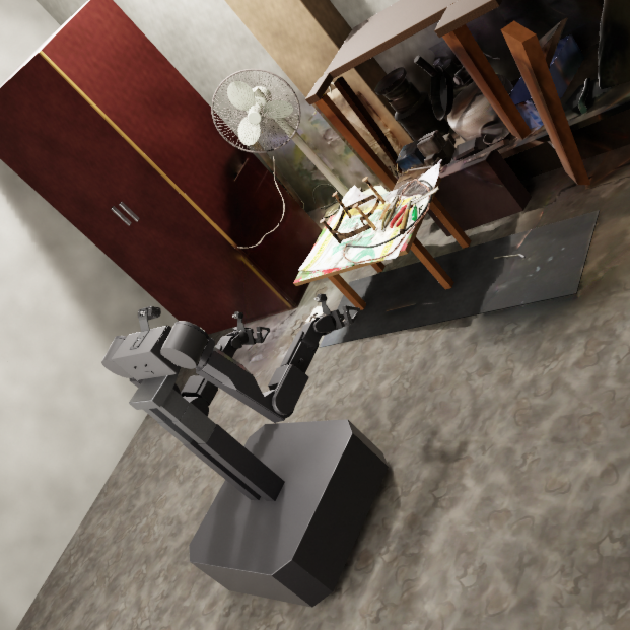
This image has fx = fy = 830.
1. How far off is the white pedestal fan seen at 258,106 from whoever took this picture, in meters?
4.13
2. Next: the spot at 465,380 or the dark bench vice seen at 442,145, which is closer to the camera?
spot at 465,380
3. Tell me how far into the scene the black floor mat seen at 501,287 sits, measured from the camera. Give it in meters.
3.27
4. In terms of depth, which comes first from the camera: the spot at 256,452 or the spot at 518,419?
spot at 518,419
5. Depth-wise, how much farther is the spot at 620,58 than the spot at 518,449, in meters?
0.51
